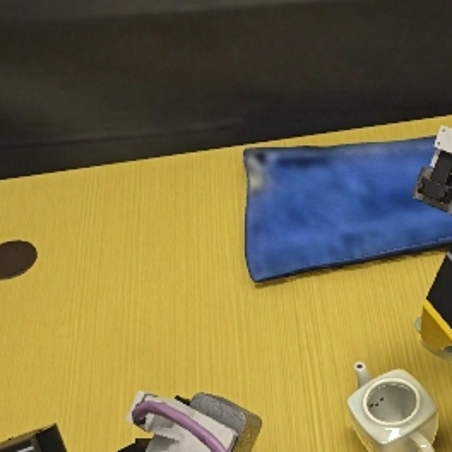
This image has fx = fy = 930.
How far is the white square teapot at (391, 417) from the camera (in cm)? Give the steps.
Actual size ≈ 7.3 cm
Endpoints: (349, 417), (437, 417)
Size in the image = 437 − 349 = 88 px
Depth = focal length × actual size ÷ size in the image = 930 × 7.3 ÷ 88 = 77.1 cm
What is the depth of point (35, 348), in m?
0.917
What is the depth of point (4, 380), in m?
0.891
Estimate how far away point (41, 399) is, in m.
0.873
